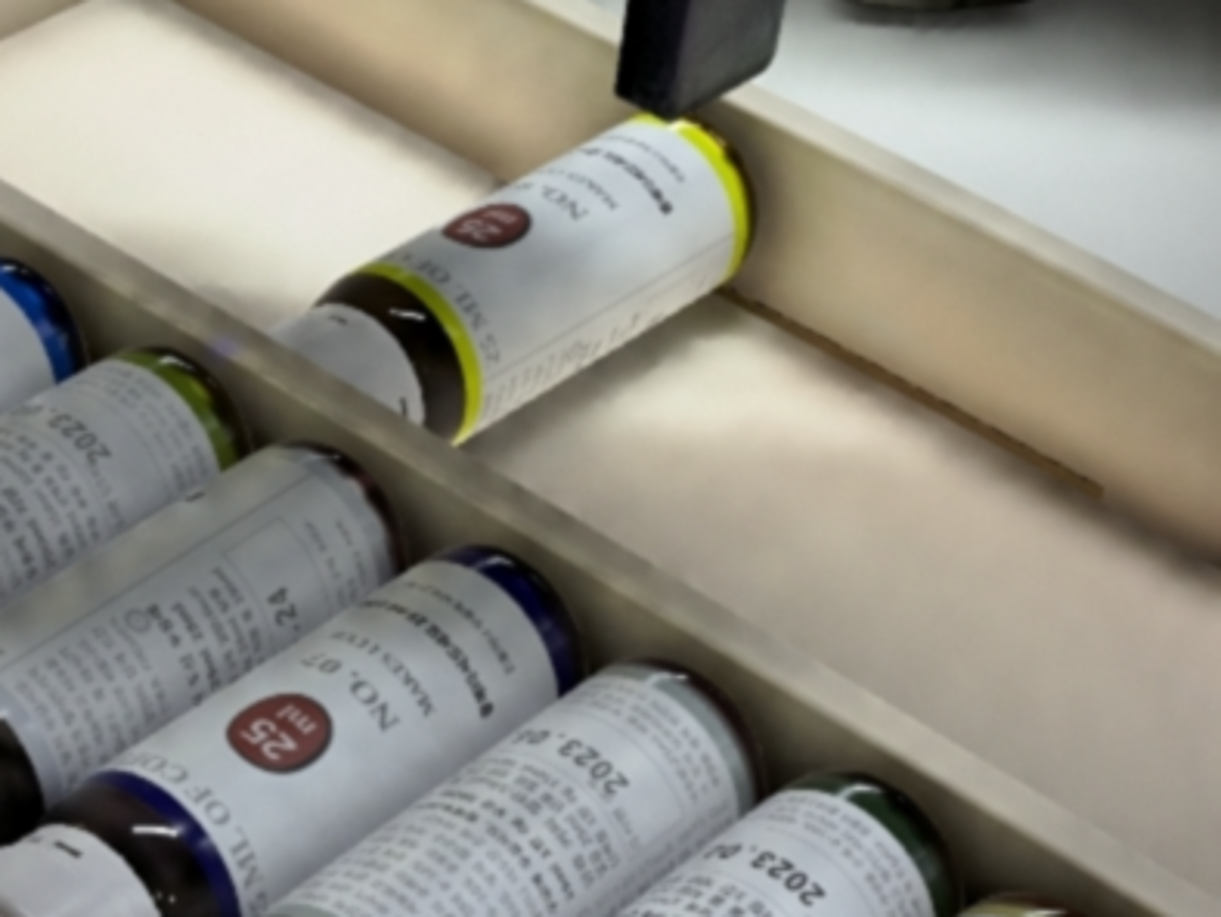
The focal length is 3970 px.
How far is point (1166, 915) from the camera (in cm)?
38.6
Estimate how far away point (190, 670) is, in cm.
40.8
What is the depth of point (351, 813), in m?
0.40
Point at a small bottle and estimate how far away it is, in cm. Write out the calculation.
Location: (574, 246)
Edges: (499, 191), (598, 356)
Span in pixels = sqrt((598 - 499)**2 + (356 - 191)**2) = 192 px
Actual span ~ 2.3 cm
Distance from the camera = focal length * actual span / span in pixels = 3970 * 2.3 / 192 = 47.6 cm
